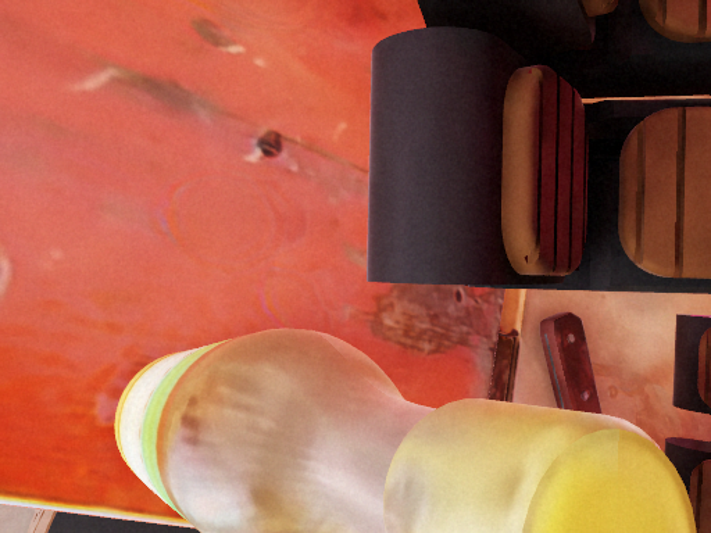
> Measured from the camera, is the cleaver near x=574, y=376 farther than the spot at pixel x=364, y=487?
yes
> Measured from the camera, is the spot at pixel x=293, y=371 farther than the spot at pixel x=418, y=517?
yes
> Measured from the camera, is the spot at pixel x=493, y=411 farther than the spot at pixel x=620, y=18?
yes
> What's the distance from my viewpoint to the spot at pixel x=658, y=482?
approximately 3.0 inches
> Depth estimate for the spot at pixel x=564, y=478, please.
approximately 2.7 inches
